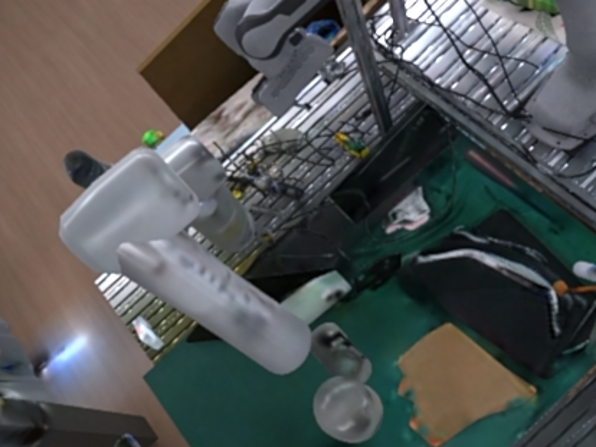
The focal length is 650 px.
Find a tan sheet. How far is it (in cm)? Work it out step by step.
Position in the image: (449, 397)
Edges: (414, 429), (489, 354)
Span in the image = √((489 − 414)² + (429 − 354)²) = 106 px
Physical span ≈ 22.2 cm
Distance = focal length × physical span / span in the image = 650 × 22.2 / 106 = 136.1 cm
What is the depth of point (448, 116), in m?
1.590
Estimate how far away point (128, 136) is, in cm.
278.5
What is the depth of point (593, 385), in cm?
129.5
